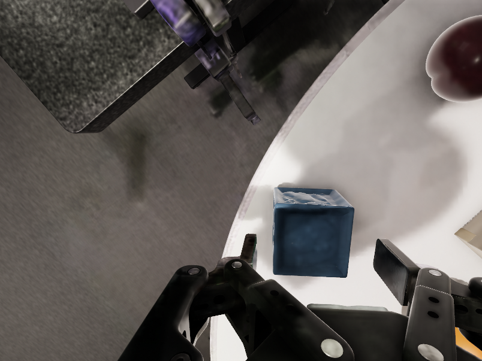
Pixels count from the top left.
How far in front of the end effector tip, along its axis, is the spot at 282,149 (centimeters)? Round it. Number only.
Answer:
6
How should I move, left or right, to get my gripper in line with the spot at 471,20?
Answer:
right
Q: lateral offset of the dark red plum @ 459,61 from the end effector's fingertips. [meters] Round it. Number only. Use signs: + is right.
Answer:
+0.09
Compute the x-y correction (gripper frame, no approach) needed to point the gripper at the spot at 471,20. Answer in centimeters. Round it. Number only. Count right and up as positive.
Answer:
(+9, +14)
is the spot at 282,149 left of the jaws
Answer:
yep
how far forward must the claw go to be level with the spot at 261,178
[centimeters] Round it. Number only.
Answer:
6
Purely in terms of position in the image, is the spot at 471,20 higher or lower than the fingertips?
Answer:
higher
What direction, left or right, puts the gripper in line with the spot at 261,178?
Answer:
left
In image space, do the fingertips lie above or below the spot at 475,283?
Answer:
above
